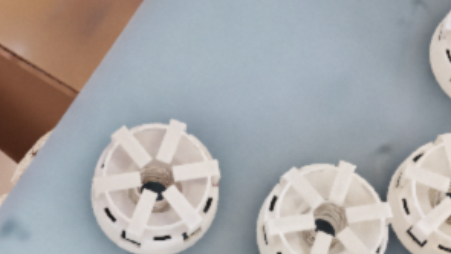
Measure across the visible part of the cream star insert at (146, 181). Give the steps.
True size ≈ 6.3 cm
Opposite edges: (94, 190), (218, 171)
Size in the image = √((218 − 94)² + (190 − 171)²) = 125 px
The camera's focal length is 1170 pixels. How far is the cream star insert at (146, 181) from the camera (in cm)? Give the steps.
Depth = focal length × true size ÷ size in the image = 1170 × 6.3 ÷ 125 = 59.0 cm
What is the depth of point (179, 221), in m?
0.59
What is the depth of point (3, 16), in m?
1.05
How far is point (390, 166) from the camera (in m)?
0.63
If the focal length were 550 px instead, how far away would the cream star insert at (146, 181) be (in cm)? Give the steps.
Depth = focal length × true size ÷ size in the image = 550 × 6.3 ÷ 125 = 27.7 cm
